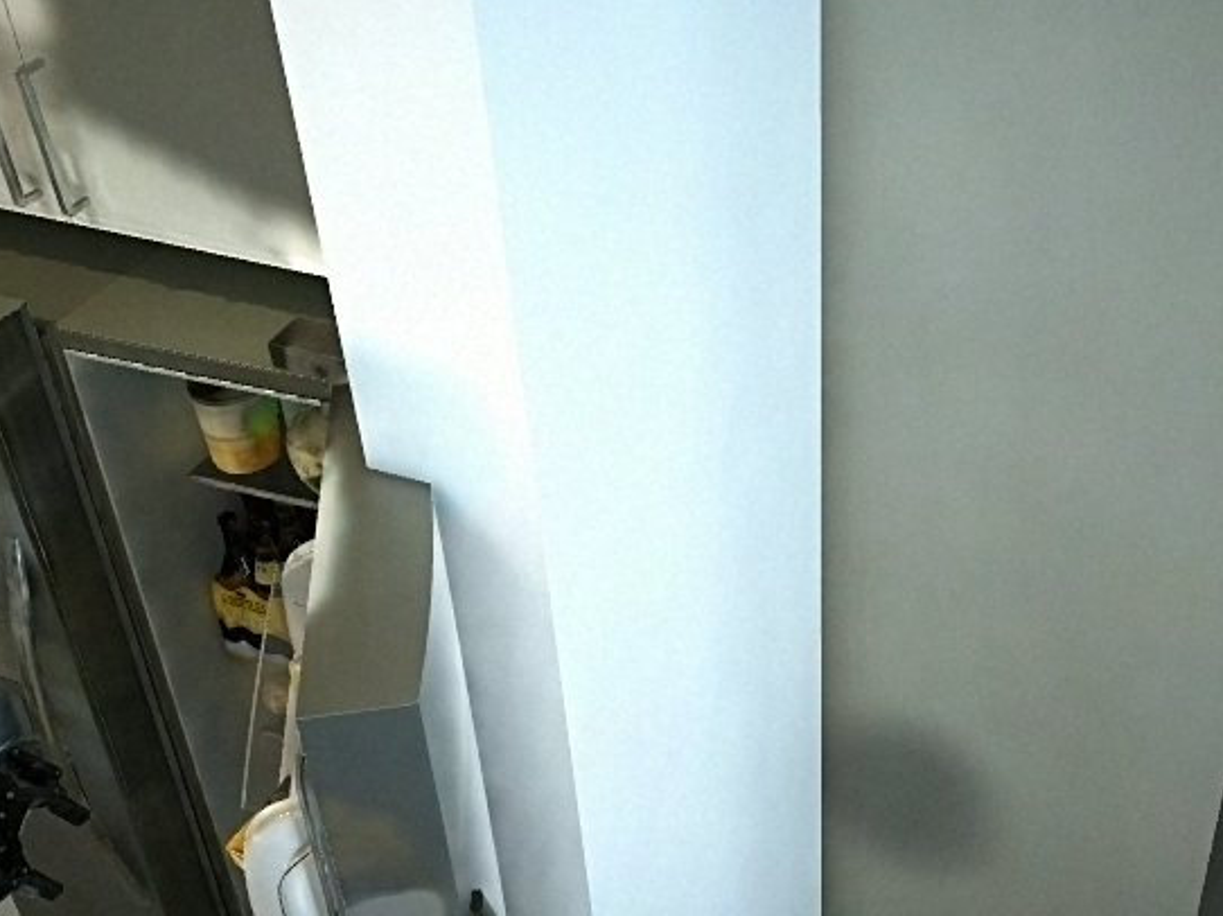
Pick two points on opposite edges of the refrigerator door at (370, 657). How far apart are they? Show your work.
Physical span ≈ 20.0 cm
Edge pixels: (257, 676), (460, 643)
Span in pixels = √((460 − 257)² + (676 − 643)²) = 206 px
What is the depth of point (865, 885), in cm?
274.1
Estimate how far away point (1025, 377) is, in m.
2.03
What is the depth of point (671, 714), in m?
1.87
